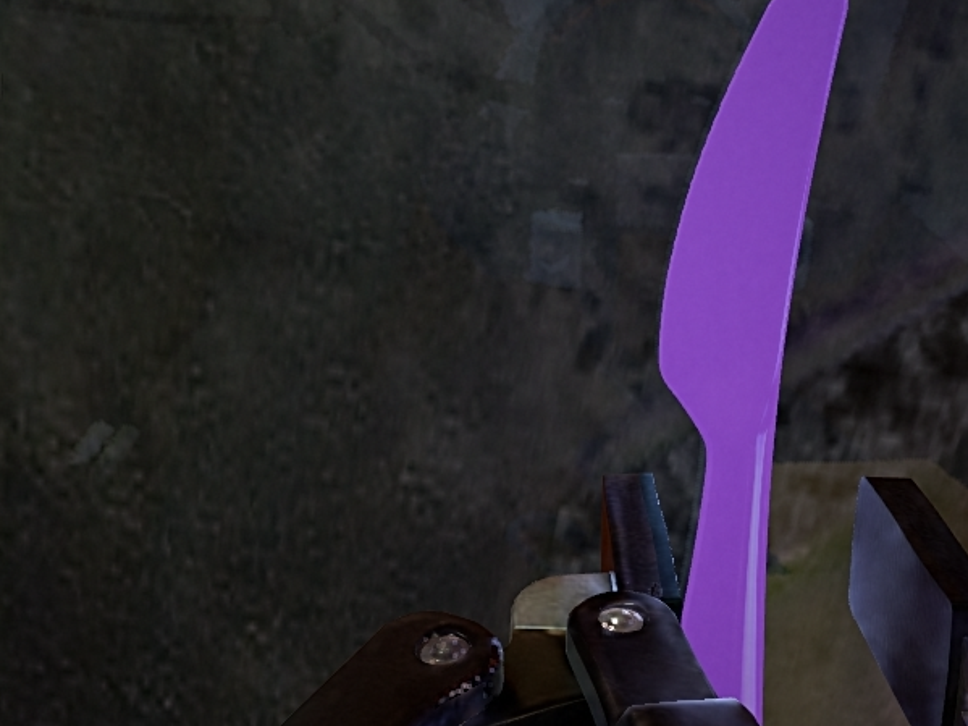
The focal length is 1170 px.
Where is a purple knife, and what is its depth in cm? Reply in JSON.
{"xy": [750, 168], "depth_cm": 19.3}
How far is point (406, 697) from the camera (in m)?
0.11
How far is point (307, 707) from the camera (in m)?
0.11
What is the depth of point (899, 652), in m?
0.15
